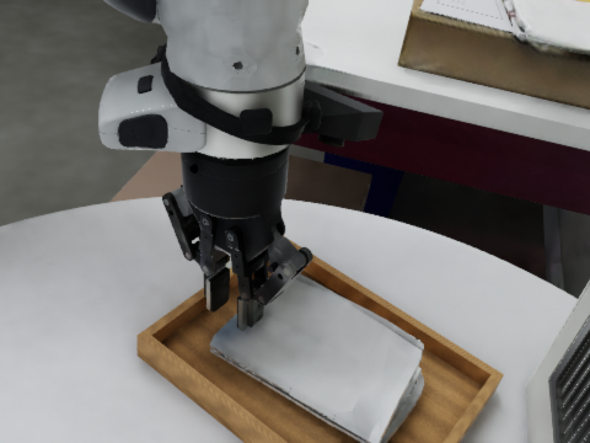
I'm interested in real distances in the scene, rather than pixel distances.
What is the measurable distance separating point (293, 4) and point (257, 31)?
0.083 feet

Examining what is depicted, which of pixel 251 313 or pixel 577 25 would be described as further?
pixel 577 25

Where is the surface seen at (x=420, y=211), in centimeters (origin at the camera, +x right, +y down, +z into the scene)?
(37.2, -3.1, 200.8)

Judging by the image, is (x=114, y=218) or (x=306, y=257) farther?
(x=114, y=218)

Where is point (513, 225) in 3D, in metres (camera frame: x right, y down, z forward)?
(0.646, 0.013, 2.016)

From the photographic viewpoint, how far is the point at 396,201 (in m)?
2.03

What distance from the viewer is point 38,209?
1.78m

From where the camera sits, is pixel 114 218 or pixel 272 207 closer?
pixel 272 207

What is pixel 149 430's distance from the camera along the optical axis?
504 mm

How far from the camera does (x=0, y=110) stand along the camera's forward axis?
82.76 inches

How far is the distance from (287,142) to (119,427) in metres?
0.25

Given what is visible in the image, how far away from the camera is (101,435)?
495 millimetres

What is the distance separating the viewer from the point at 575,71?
3.111 feet

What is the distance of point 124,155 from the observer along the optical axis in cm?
201.2

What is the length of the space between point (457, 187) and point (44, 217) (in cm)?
165.0

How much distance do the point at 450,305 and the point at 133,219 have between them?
322 millimetres

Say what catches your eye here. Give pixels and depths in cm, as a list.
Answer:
- white folded towel [379, 393]: 49.8 cm
- wooden tray wall [231, 407]: 49.9 cm

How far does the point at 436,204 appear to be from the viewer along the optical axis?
2043 millimetres
